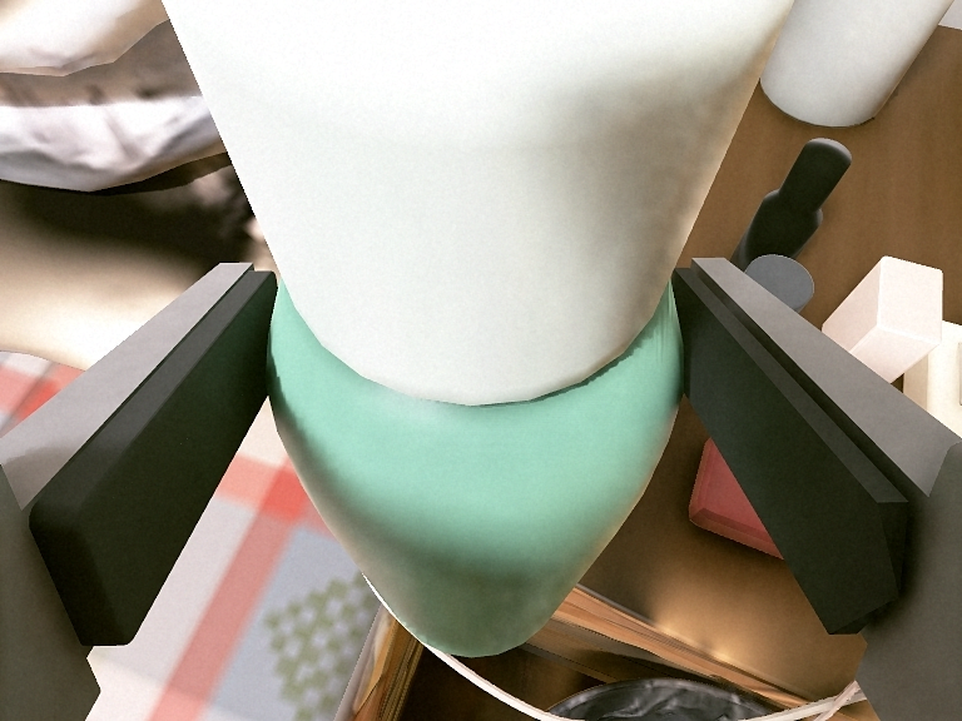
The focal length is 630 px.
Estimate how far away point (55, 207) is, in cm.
36.5
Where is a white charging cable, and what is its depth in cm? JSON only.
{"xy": [449, 661], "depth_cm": 28.7}
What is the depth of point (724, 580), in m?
0.266
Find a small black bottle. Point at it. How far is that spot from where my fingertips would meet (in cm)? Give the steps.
Where the fingertips would meet: at (473, 312), depth ≈ 8.1 cm
Small black bottle: at (777, 217), depth ≈ 29.9 cm
Ahead = object depth - fingertip depth = 29.9 - 8.1 = 21.8 cm
Right of the fingertips ≈ 14.2 cm
Down from the fingertips ≈ -6.2 cm
Total distance = √(ahead² + right² + down²) = √(21.8² + 14.2² + (-6.2)²) = 26.7 cm
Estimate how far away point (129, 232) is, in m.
0.360
